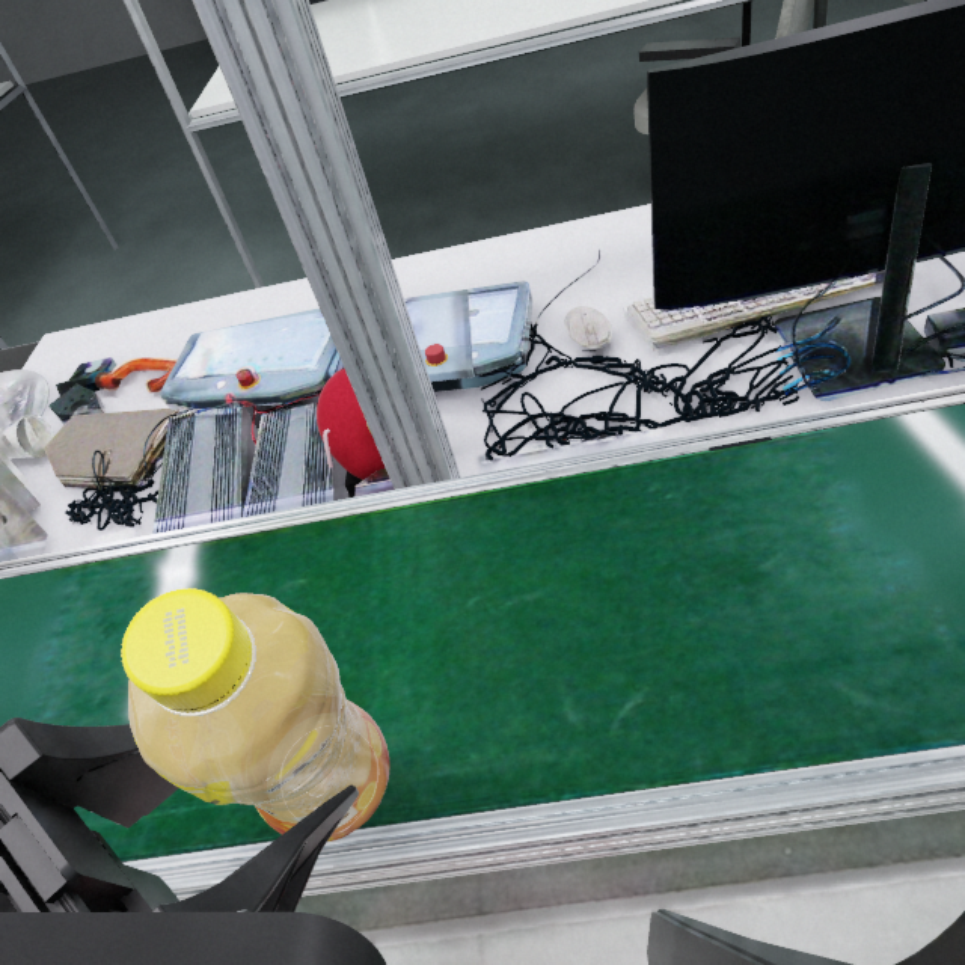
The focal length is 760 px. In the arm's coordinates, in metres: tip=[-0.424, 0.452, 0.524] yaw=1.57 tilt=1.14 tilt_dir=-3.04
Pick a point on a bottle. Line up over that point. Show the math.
Bottle: pixel (297, 747)
Spot straight below the gripper: below the image
Offset right in the image ~ -0.066 m
Offset up in the image ~ 0.071 m
Image right, in the arm's axes = (cos(yaw), sin(yaw)) = (cos(1.57), sin(1.57)) = (0.001, 1.000)
Image up, in the arm's axes = (-sin(yaw), cos(yaw)) = (-1.000, 0.001)
Move = offset right * image right + offset up * image up = -0.066 * (0.001, 1.000) + 0.071 * (-1.000, 0.001) = (-0.071, -0.066) m
Goal = tip + move = (-0.424, 0.452) + (-0.071, -0.066) = (-0.495, 0.386) m
Length of the move = sqrt((-0.071)**2 + (-0.066)**2) = 0.097 m
Lined up before moving (within 0.02 m)? 0.097 >= 0.02, so no
